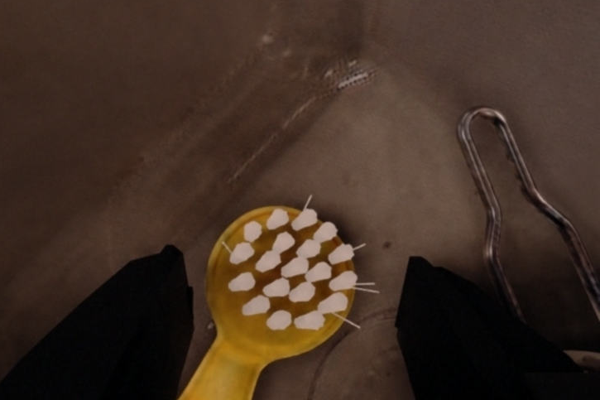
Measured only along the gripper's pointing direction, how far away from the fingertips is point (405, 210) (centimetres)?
3.0 cm in the pointing direction.
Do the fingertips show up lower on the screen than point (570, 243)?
Yes.
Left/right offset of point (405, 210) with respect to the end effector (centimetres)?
From here, 3.6 cm right.
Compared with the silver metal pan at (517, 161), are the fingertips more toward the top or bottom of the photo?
The fingertips are closer to the bottom edge than the silver metal pan at (517, 161).
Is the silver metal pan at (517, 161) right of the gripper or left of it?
The answer is right.
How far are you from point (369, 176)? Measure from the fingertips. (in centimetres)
Close to 4.6 cm.
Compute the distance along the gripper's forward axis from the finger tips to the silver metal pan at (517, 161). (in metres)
Roughly 0.009 m ahead of the tips.
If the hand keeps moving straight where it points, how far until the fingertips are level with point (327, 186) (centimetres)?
About 3.4 cm.
